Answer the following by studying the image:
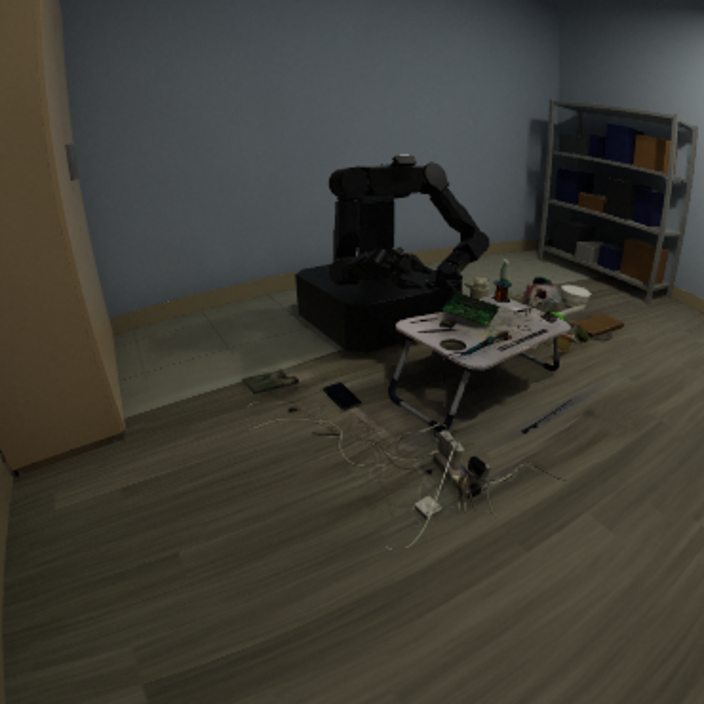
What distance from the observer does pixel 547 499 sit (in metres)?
1.110

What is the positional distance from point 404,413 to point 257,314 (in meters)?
1.155

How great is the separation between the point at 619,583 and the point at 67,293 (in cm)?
166.1

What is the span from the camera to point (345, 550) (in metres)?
0.986

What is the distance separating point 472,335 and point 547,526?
0.668m

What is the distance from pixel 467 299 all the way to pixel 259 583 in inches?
47.45

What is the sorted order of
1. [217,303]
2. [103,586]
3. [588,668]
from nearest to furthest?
[588,668] < [103,586] < [217,303]

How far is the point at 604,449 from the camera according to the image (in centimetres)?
128.7

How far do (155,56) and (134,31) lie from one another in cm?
18.6

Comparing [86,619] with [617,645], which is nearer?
[617,645]

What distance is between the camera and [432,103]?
8.711 ft

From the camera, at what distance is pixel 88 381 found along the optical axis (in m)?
1.239

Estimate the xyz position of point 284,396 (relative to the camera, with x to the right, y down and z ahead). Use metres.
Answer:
(-0.245, 0.161, 1.608)

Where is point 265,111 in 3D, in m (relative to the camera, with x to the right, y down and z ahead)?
(-0.455, -1.333, 2.195)

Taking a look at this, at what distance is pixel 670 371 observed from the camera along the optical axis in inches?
69.41

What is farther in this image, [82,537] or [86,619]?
[82,537]

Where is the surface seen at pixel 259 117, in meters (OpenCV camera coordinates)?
(-0.484, -1.297, 2.194)

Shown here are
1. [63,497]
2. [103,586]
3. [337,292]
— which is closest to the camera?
[103,586]

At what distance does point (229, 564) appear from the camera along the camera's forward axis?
37.27 inches

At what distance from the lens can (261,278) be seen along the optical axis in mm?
2586

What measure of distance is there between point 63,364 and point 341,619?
1079 mm

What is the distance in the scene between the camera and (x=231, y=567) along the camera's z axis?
3.073 ft

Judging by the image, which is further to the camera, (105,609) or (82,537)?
(82,537)
